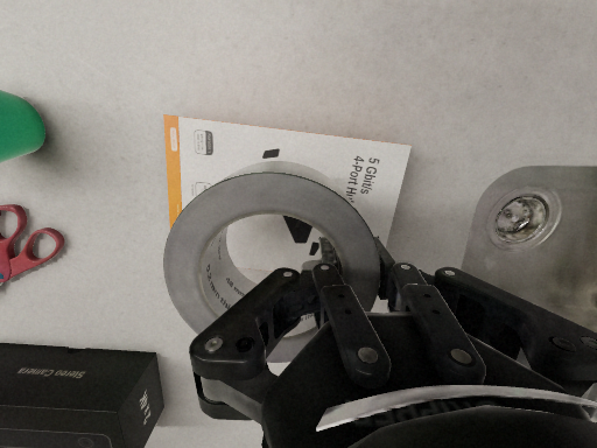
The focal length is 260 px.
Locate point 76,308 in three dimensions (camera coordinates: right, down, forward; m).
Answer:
(-0.265, 0.101, 0.306)

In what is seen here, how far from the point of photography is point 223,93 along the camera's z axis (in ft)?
0.744

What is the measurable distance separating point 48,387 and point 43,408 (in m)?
0.025

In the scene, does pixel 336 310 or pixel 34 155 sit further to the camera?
pixel 34 155

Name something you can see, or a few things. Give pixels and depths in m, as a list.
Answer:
- sink strainer (526, 215): 0.450 m
- red scissors (6, 267): 0.278 m
- tape roll (208, 275): 0.148 m

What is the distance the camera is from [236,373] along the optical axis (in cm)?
7.7

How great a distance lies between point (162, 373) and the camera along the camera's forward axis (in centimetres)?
34.1

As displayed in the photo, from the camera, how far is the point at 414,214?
26.3cm

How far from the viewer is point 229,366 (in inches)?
2.98

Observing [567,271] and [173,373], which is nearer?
[173,373]

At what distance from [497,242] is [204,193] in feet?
1.643

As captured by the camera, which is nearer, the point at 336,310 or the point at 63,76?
the point at 336,310

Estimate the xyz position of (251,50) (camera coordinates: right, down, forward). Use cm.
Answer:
(-4.0, -14.6, 21.6)

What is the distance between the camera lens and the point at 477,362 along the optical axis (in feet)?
0.224

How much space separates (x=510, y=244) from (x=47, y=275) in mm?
667

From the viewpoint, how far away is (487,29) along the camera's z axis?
0.686ft

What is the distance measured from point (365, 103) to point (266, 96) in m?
0.088

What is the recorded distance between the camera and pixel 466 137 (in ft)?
0.778
